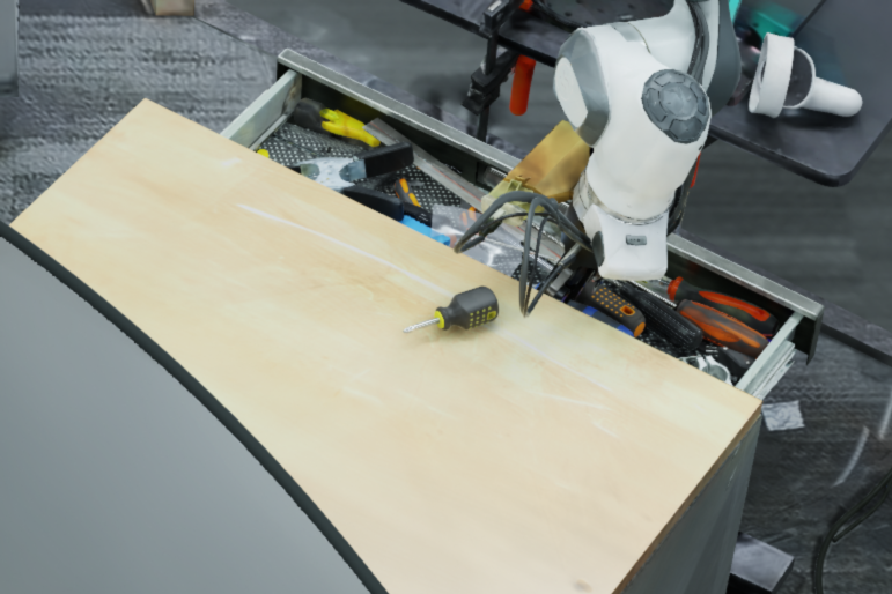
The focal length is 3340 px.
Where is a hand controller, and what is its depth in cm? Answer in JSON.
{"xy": [789, 87], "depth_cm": 352.0}
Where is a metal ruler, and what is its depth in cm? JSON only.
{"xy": [436, 166], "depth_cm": 347.5}
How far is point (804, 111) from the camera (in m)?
3.549
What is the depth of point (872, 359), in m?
4.428
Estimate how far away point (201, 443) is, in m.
2.397
